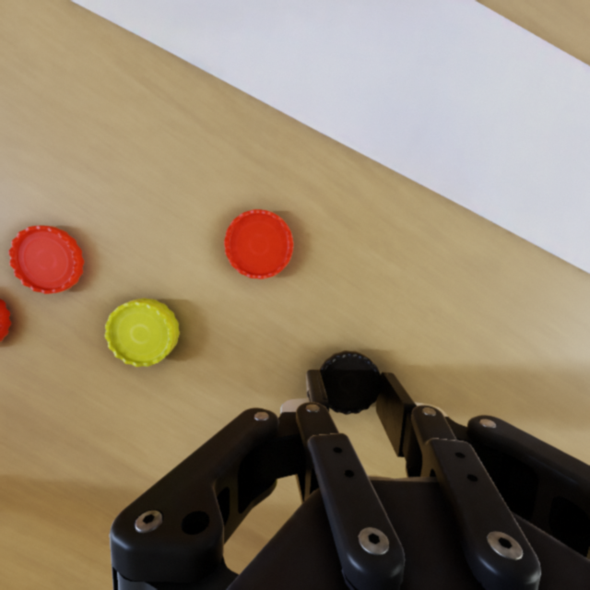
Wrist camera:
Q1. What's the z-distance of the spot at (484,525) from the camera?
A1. Maybe 68 millimeters.

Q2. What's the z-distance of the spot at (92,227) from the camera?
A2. Maybe 158 millimeters.

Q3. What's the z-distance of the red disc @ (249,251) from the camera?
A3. Maybe 155 millimeters.

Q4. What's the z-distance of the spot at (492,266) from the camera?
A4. Maybe 160 millimeters.

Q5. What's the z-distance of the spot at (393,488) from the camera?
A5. Maybe 86 millimeters.

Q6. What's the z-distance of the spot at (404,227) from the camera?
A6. Maybe 157 millimeters.

